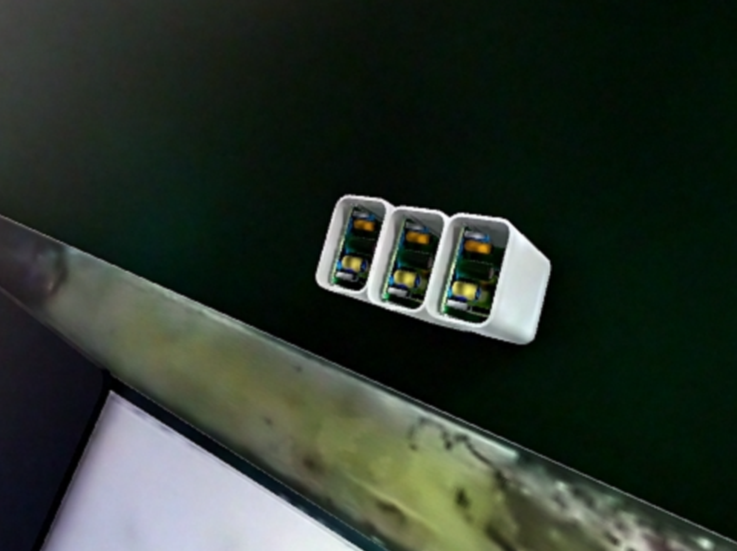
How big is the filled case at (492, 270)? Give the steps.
Physical size ≈ 3.8 cm
Endpoints: (477, 333), (505, 219)
Size in pixels = √((505 − 477)² + (333 − 219)²) = 117 px
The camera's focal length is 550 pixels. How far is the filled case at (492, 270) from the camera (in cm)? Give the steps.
Distance from the camera = focal length × physical size ÷ size in pixels = 550 × 3.8 ÷ 117 = 17.9 cm
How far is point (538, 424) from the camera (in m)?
0.206
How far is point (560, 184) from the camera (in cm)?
22.5
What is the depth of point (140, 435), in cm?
27.0
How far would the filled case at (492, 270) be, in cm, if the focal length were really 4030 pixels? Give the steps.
Distance from the camera = focal length × physical size ÷ size in pixels = 4030 × 3.8 ÷ 117 = 130.9 cm
